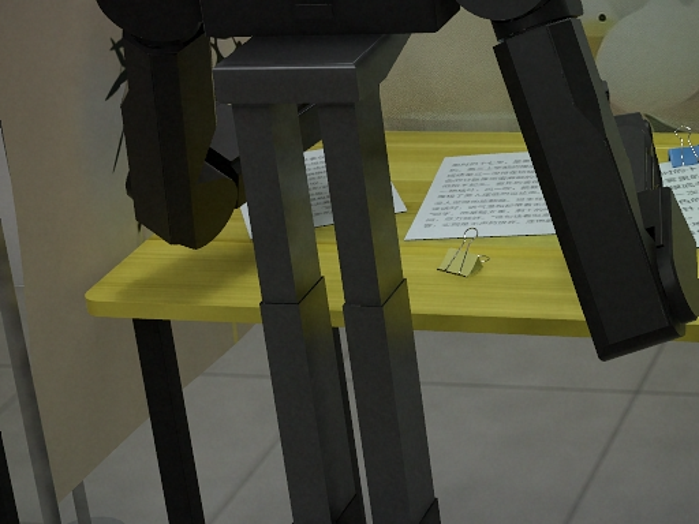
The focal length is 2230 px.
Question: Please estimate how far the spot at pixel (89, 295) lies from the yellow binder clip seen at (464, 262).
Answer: Roughly 0.47 m in a straight line.

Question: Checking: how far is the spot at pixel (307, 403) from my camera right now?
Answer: The spot at pixel (307, 403) sits about 2.38 m away.

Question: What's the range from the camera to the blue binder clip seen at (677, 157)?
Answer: That's 2.92 m.

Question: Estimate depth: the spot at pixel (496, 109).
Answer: About 3.14 m.

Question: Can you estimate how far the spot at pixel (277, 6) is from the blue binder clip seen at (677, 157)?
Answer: My estimate is 0.80 m.

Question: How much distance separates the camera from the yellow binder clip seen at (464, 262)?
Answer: The depth is 2.68 m.

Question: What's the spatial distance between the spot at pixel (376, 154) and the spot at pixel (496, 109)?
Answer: Looks like 0.88 m.

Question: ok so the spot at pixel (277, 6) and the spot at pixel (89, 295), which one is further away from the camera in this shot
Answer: The spot at pixel (89, 295), by depth.

